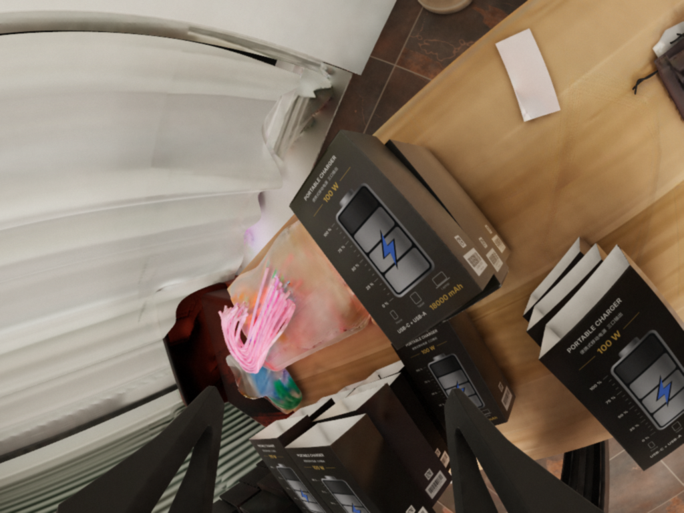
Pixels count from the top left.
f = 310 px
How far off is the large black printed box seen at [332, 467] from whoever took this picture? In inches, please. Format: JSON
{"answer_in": 11.0}

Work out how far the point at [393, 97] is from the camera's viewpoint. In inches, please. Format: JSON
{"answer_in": 44.4}

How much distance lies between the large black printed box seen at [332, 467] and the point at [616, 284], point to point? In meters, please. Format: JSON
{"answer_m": 0.313}

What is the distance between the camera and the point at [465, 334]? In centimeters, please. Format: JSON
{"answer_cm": 37.5}

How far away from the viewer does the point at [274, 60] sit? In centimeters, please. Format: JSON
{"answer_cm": 134.5}

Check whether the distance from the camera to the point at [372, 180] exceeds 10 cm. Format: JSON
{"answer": true}

